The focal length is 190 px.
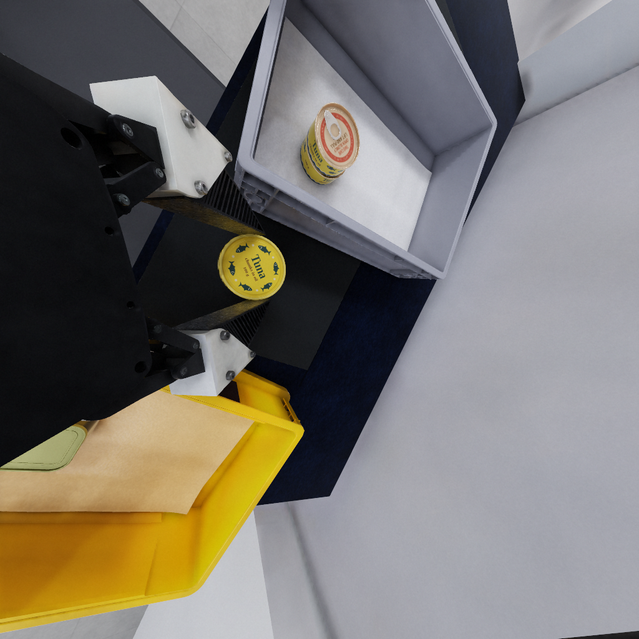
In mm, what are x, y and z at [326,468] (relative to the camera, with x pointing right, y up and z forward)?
(19, -400, 509)

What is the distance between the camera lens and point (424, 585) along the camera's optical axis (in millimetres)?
372

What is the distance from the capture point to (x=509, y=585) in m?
0.302

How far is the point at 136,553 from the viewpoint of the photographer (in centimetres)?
26.2

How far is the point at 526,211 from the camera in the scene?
480mm

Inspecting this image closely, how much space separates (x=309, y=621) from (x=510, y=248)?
110.4cm

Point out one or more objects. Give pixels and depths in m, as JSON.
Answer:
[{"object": "grey rectangular box", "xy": [390, 69], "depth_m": 0.306}, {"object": "yellow rectangular box", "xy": [117, 545], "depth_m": 0.259}, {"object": "round yellow can", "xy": [244, 264], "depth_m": 0.207}]

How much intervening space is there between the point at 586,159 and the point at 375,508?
96.6cm

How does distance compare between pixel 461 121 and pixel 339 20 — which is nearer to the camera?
pixel 339 20

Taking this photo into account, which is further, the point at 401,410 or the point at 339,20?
the point at 401,410

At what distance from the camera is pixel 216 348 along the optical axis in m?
0.125

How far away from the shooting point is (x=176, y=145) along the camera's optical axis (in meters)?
0.093

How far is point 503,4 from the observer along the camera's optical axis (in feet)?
1.437

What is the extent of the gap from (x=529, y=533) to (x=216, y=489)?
0.533 metres

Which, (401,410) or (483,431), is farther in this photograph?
(401,410)

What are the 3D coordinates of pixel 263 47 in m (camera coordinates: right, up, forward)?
(-0.051, 0.246, 0.171)

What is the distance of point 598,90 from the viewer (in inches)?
18.11

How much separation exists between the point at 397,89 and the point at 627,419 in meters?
0.635
